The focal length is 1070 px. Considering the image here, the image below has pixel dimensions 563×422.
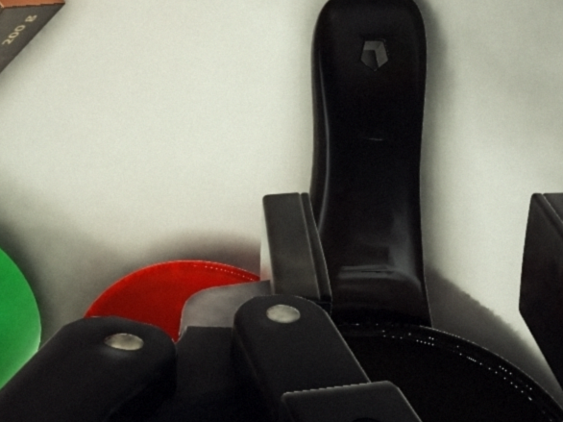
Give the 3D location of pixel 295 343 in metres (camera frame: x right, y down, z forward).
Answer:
(0.002, 0.015, 0.119)

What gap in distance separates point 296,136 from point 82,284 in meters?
0.081

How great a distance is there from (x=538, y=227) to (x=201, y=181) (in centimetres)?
11.2

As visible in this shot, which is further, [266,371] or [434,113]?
[434,113]

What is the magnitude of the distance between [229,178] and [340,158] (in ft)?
0.150

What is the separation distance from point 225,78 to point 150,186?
3.7cm

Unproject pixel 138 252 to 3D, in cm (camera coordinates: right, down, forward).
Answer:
(-3.7, 1.1, 27.6)

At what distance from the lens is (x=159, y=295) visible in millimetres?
268

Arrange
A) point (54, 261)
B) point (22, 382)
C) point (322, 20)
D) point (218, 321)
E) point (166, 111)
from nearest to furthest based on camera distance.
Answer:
point (22, 382)
point (218, 321)
point (322, 20)
point (166, 111)
point (54, 261)

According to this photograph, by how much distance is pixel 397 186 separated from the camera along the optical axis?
220 millimetres

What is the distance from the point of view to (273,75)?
9.48 inches

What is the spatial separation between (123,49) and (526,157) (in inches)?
3.88

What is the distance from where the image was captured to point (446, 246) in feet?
0.781

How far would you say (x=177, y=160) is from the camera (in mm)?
260

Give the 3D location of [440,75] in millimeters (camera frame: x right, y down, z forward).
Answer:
(33, -28, 224)

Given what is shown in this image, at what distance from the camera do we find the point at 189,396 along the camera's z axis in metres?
0.120

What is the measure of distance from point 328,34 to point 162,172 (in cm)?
6.8

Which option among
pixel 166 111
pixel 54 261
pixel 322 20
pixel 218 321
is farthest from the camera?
pixel 54 261

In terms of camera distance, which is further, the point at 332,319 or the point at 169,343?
the point at 332,319

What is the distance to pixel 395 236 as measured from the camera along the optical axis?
0.222 meters

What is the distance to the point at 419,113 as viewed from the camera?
0.217 metres

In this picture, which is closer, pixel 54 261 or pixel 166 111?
pixel 166 111

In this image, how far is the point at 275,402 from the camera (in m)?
0.109
